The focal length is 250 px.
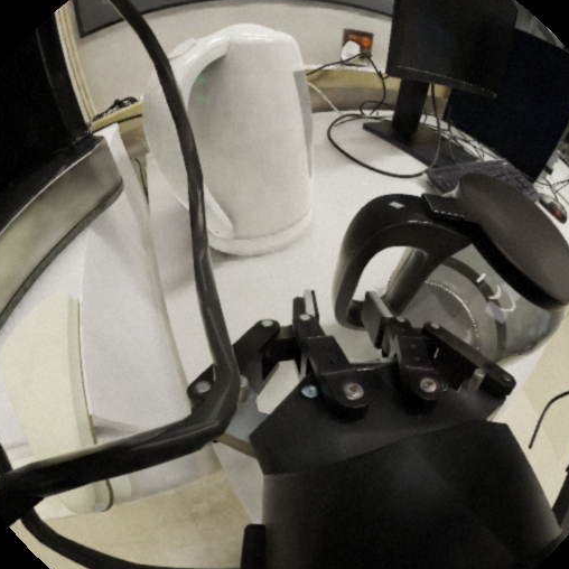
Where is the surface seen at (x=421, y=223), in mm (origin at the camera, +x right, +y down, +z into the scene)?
(67, -31, 110)

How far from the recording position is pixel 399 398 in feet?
0.240

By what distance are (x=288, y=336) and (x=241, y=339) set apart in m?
0.023

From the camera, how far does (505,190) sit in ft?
0.425

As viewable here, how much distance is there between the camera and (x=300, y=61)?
165mm

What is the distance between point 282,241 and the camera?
0.965 feet

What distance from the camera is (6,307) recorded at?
10.0cm

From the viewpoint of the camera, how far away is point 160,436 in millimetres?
24

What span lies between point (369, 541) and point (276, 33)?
0.279m

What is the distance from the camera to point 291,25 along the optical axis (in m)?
0.394

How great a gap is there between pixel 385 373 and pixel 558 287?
11.9cm

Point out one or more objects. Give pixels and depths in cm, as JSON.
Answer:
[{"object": "glass coffee pot", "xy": [478, 244], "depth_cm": 10.9}, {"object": "black computer monitor", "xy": [422, 55], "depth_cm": 24.6}]

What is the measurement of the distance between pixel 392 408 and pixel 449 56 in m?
0.570

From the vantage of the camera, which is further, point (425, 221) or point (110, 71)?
point (110, 71)

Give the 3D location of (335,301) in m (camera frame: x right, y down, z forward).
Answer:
(0.036, 0.012, 0.176)

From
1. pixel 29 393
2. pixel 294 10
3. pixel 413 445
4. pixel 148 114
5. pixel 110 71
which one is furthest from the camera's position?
pixel 294 10

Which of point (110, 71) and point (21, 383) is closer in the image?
point (21, 383)

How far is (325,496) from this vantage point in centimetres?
3.3
